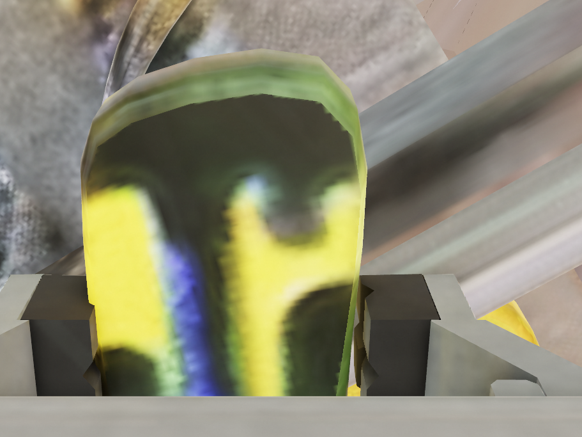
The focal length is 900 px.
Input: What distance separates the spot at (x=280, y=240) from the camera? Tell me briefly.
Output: 12.2 cm, roughly.
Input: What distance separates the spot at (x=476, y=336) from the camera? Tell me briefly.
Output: 11.7 cm, roughly.
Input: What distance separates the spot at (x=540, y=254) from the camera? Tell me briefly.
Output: 16.8 cm, roughly.
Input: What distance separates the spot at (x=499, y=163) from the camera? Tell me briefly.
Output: 20.3 cm, roughly.
